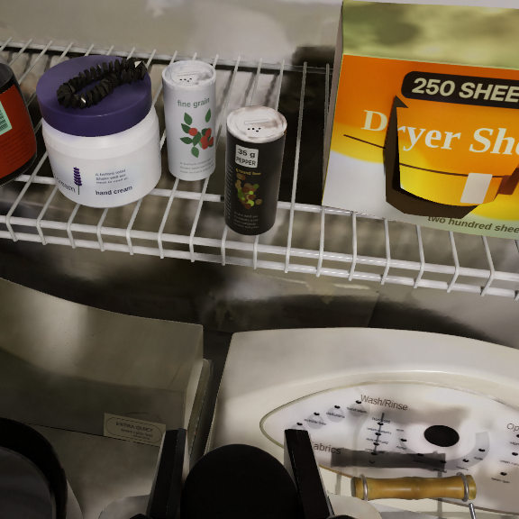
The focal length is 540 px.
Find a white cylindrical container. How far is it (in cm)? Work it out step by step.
Location: (189, 111)
Endpoints: (188, 60), (188, 181)
Size in pixels = 181 - 60 = 121 px
True size ≈ 9.6 cm
Depth = focal length * true size / size in pixels = 540 * 9.6 / 121 = 42.8 cm
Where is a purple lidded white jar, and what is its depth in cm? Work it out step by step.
Location: (115, 182)
Endpoints: (51, 166), (160, 152)
Size in pixels = sqrt((160 - 51)^2 + (166 - 152)^2) = 110 px
True size ≈ 8.6 cm
Depth = focal length * true size / size in pixels = 540 * 8.6 / 110 = 42.2 cm
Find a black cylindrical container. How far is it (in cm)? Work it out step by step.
Location: (255, 195)
Endpoints: (253, 235), (256, 105)
Size in pixels = sqrt((256 - 253)^2 + (235 - 105)^2) = 130 px
True size ≈ 9.5 cm
Depth = focal length * true size / size in pixels = 540 * 9.5 / 130 = 39.5 cm
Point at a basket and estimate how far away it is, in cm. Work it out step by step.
Location: (414, 489)
Endpoints: (350, 487), (475, 487)
Size in pixels = 475 - 350 = 125 px
True size ≈ 10.8 cm
Depth = focal length * true size / size in pixels = 540 * 10.8 / 125 = 46.7 cm
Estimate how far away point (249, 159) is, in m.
0.364
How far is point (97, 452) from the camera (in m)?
0.620
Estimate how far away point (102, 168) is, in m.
0.407
